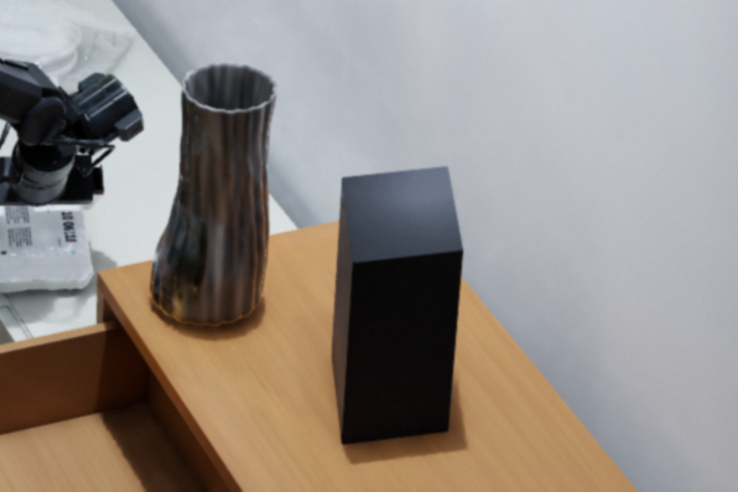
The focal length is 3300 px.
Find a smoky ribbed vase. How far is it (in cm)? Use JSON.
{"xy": [222, 164], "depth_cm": 290.5}
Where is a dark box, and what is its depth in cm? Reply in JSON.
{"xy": [386, 222], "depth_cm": 281.5}
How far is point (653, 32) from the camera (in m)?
2.723
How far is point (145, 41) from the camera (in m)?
3.817
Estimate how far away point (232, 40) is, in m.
3.572
